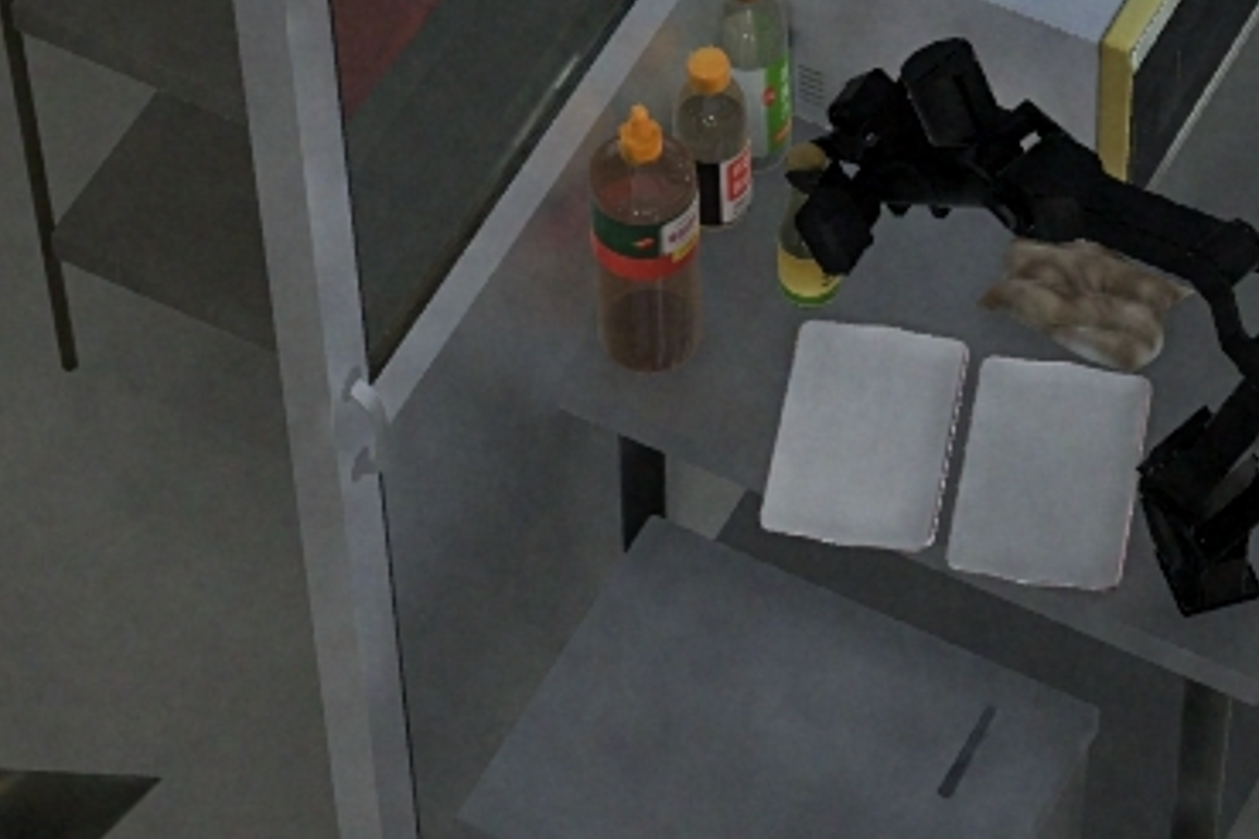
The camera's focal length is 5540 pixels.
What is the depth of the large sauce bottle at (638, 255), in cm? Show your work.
Real size ≈ 8.1 cm
Edges: (594, 258), (698, 251)
Size in pixels = √((698 − 594)² + (258 − 251)²) = 104 px
Distance = focal length × real size / size in pixels = 5540 × 8.1 / 104 = 431.5 cm
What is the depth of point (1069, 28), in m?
4.249
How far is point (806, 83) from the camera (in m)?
4.484
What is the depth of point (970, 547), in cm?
426.2
